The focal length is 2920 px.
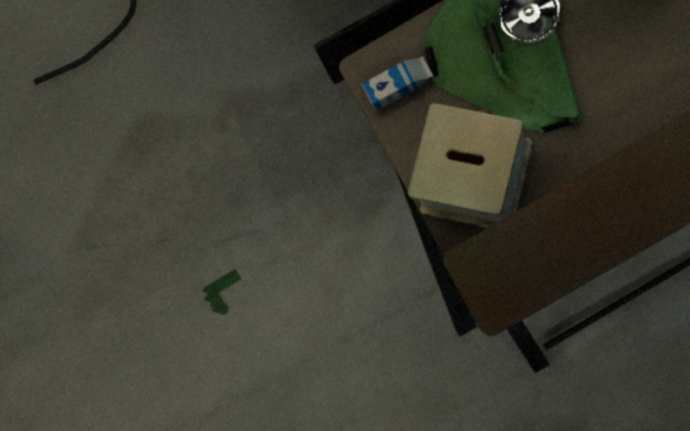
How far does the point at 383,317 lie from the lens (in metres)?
5.257

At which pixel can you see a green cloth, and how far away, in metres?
(504, 87), 4.562 metres

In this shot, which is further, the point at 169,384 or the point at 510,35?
the point at 169,384

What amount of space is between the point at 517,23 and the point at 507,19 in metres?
0.018

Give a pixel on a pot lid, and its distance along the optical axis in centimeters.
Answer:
[522, 25], 457.1 centimeters

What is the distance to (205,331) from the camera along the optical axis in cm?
532.4

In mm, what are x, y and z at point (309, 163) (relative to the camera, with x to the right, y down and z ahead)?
(-64, -95, 5361)

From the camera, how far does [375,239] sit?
17.377 feet

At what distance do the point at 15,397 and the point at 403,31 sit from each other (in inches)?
47.31

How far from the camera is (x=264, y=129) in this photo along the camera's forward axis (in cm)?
539.7

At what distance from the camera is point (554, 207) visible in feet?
14.337

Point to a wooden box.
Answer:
[435,179]

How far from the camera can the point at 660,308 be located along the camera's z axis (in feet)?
16.893

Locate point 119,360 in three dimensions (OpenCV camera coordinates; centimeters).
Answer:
(-41.2, 26.5, 534.7)

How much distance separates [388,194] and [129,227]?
49.1cm

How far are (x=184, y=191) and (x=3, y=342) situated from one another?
437 mm

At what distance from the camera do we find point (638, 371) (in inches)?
201.97

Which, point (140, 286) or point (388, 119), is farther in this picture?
point (140, 286)

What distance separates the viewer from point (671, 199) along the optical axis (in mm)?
4335
